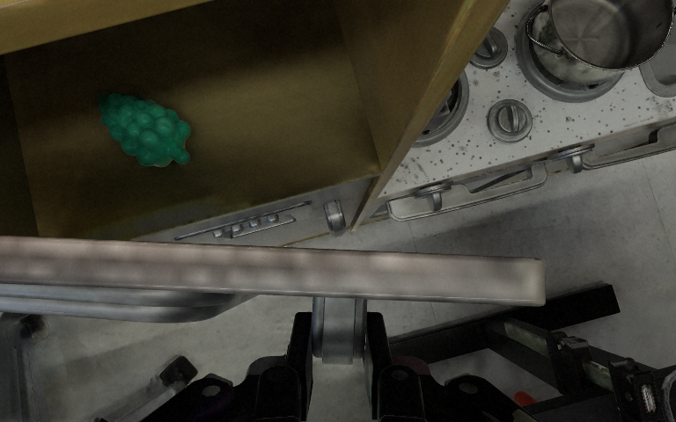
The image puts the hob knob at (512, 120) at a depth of twenty inches.
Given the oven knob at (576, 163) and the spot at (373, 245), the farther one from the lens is the spot at (373, 245).
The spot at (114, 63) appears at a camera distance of thirteen inches.
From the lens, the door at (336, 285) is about three inches away.
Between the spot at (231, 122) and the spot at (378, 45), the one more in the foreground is the spot at (378, 45).
